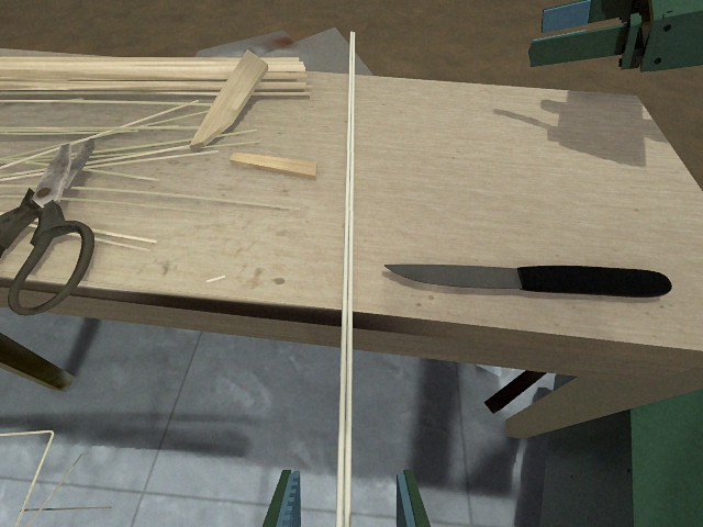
[INFO] offset to the black handled shears, gripper frame: Left 0.240 m / up 0.116 m / forward 0.143 m.
[INFO] fingertips to the broad wooden strip at (238,83) along approach axis: 0.272 m.
[INFO] the black handled knife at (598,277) forward distance from tips along the approach axis: 0.119 m.
[INFO] gripper advance to level with the thin pale wooden stick at (341,422): 0.064 m.
[INFO] fingertip proximity the point at (690,302) or the point at (439,228): The point at (439,228).
